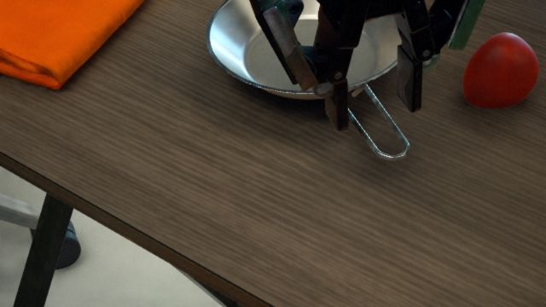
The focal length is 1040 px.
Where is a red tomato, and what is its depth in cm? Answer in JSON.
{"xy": [490, 77], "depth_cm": 63.5}
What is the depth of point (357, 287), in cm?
54.2
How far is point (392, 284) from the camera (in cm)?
54.3
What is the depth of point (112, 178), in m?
0.616
